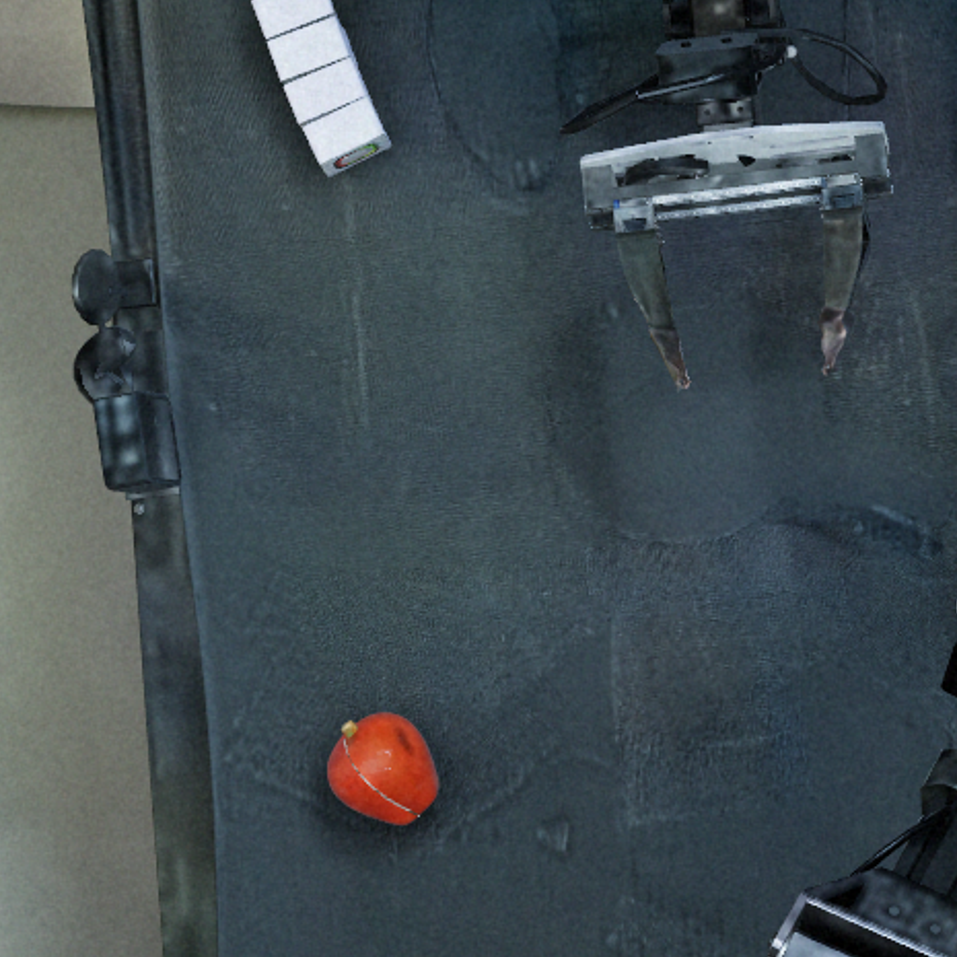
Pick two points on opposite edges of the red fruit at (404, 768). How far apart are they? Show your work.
True size: about 5.4 cm
Edge pixels: (358, 721), (434, 798)
Size in pixels = sqrt((434 - 358)^2 + (798 - 721)^2) = 108 px
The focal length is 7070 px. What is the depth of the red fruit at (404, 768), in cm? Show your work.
Distance = focal length * true size / size in pixels = 7070 * 5.4 / 108 = 353.5 cm
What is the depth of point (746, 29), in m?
3.43
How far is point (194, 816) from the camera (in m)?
3.58
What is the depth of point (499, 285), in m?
3.60
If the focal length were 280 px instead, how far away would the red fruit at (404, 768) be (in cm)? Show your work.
Distance = focal length * true size / size in pixels = 280 * 5.4 / 108 = 14.0 cm
